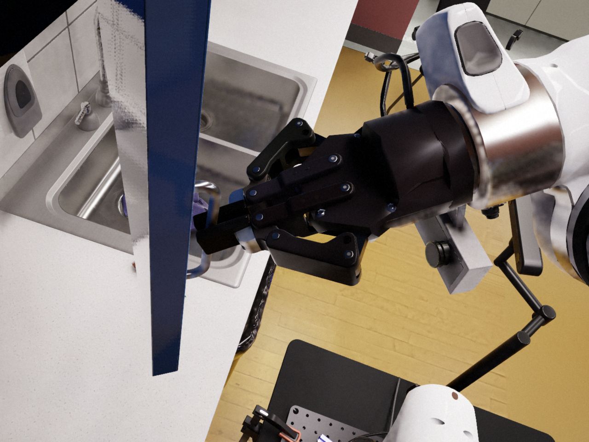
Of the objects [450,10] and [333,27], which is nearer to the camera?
[450,10]

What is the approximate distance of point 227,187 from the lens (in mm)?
1403

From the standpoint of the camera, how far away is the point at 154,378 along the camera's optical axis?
3.026ft

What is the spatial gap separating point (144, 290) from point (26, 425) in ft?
2.257

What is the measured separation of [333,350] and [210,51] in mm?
1218

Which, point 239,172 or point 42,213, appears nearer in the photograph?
point 42,213

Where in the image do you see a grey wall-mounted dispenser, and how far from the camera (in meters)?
(18,90), 0.881 meters

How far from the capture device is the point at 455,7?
281mm

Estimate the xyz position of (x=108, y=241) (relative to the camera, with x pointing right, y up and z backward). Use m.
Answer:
(-0.404, -0.045, -1.068)

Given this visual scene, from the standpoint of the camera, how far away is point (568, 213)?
1.076ft

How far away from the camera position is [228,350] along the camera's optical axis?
98.6 cm

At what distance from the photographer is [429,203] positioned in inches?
11.92

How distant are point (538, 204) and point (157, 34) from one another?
0.314 metres

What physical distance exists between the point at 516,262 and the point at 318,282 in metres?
1.408

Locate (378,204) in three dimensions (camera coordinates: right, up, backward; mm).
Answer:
(52, 10, -304)

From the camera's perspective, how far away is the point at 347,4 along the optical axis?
6.371ft

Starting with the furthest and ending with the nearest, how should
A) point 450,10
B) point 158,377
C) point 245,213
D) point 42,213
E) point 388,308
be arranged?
1. point 388,308
2. point 42,213
3. point 158,377
4. point 245,213
5. point 450,10

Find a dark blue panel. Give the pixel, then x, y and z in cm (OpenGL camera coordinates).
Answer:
(154, 165), at (-5.4, 2.2, -19.0)

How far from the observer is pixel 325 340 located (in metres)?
2.005
